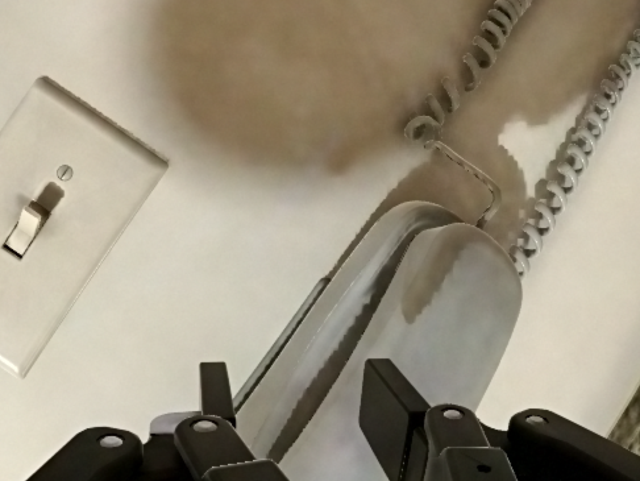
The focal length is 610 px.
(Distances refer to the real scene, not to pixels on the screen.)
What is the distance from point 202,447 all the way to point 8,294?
0.169 m

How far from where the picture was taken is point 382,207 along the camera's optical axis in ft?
0.929

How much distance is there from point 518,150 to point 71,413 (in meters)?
0.252

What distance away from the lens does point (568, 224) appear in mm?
315

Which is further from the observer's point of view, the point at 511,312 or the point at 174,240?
the point at 174,240

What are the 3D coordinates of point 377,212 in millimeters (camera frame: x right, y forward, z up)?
(27, 283, 13)

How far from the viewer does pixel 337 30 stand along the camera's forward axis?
0.273 meters

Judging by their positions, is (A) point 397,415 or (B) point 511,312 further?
(B) point 511,312

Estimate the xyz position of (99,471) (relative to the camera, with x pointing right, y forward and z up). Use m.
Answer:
(-0.037, 0.094, -0.040)

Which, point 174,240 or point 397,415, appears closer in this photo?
point 397,415

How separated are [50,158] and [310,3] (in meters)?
0.137

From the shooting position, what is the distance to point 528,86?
304 mm

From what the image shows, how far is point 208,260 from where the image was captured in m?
0.262

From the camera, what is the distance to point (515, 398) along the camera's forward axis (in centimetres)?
31.2

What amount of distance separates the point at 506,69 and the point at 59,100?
217 mm

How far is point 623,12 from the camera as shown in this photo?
1.061 feet

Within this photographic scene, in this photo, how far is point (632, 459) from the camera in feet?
0.353
